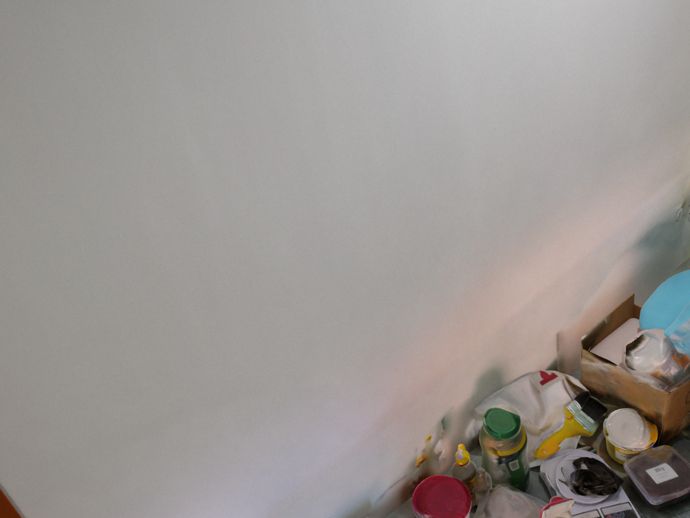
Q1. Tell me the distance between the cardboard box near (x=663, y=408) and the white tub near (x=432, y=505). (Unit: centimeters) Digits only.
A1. 60

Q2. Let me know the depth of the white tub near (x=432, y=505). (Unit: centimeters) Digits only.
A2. 150

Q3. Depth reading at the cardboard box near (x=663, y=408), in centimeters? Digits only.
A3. 157

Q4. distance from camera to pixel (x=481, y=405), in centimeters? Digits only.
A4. 168

